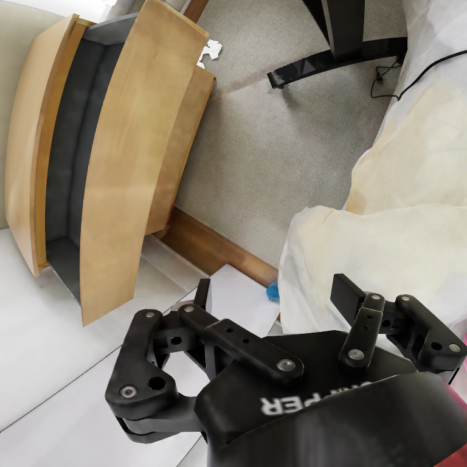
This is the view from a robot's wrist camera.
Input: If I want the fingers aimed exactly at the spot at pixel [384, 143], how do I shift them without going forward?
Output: Right by 19.1 cm, up by 13.8 cm
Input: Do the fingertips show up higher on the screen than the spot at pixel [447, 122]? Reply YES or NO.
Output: NO
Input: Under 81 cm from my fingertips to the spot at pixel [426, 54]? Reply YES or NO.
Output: YES
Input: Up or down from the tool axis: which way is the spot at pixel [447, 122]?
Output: Up
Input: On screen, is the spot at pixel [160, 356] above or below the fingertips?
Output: Below
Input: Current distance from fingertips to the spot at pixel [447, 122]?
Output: 25.7 cm
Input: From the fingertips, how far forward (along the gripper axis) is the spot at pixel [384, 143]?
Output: 13.3 cm
